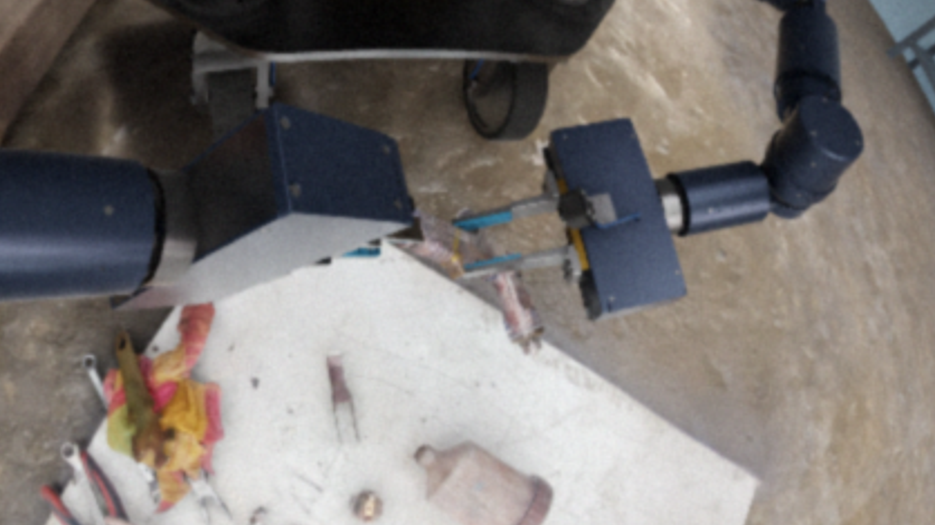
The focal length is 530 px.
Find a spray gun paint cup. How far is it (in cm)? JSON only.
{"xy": [466, 501], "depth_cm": 49.2}
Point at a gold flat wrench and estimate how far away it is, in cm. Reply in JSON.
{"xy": [144, 416], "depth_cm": 46.6}
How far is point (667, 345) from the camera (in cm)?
71.0
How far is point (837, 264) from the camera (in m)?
0.91
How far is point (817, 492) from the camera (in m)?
0.73
